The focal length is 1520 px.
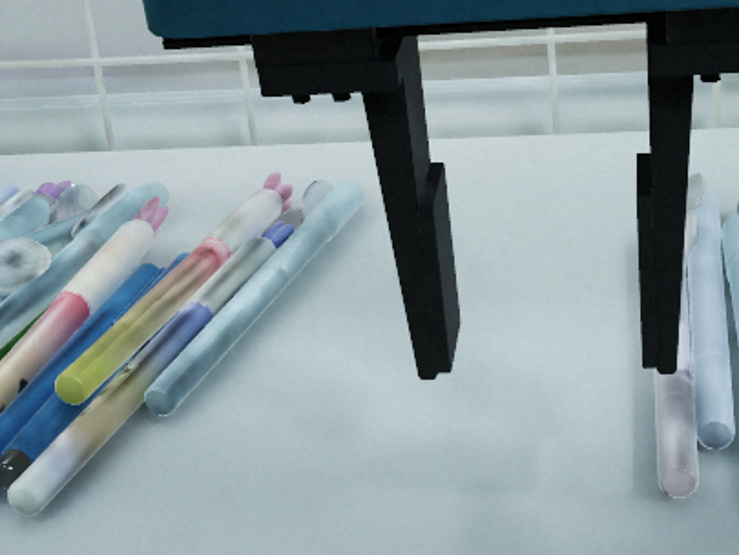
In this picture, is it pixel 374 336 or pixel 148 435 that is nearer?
pixel 148 435

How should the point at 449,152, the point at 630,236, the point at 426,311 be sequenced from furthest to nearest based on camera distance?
the point at 449,152, the point at 630,236, the point at 426,311

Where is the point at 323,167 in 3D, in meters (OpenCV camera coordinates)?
(-0.017, -0.041, 0.564)

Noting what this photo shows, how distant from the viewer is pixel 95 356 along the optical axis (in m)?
0.392

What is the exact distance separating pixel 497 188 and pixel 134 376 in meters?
0.175

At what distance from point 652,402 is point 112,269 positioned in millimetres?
168

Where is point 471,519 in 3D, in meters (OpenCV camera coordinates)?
(0.022, 0.053, 0.333)

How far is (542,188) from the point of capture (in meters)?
0.518

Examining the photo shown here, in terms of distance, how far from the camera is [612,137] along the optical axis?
1.838 ft

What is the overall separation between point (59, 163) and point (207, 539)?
0.296m

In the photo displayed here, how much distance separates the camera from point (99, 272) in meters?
0.445

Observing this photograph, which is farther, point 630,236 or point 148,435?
point 630,236

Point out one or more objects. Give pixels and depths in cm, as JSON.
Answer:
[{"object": "light blue pen", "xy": [703, 252], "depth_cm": 42.8}]

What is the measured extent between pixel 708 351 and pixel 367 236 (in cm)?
15.2

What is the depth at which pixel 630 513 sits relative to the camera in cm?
32.8

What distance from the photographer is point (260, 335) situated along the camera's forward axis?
0.434 meters

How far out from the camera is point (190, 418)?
39.1 centimetres

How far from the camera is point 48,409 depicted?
0.383 metres
